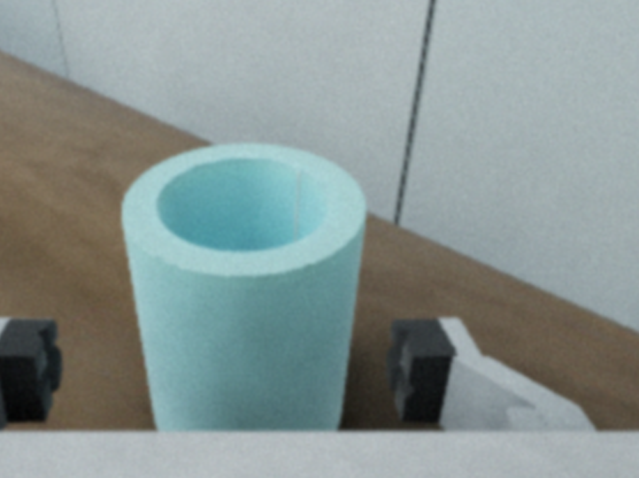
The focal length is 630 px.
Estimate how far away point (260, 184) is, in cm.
18.7
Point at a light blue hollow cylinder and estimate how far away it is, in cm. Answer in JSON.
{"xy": [265, 357], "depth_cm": 15.6}
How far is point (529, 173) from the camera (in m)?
0.30
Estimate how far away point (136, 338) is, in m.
0.24
